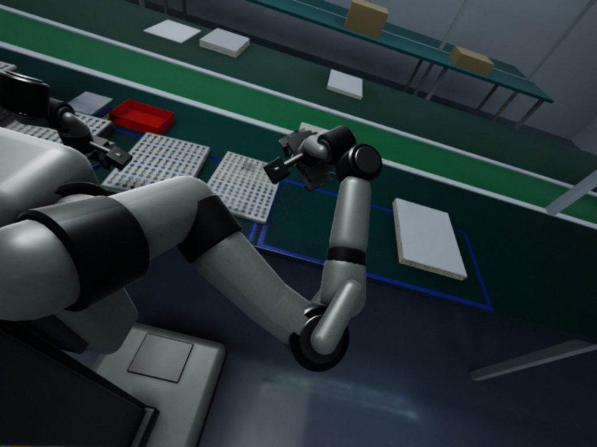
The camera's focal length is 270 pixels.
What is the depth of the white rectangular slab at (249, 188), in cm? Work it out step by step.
Actual size ≈ 23.9 cm
Edges: (211, 176), (274, 196)
Size in the image = √((274 - 211)² + (196 - 176)²) = 66 px
Depth = focal length × actual size / size in the image = 270 × 23.9 / 66 = 97.8 cm
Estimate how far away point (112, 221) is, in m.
0.24
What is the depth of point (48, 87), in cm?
47.3
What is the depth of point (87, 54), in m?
1.32
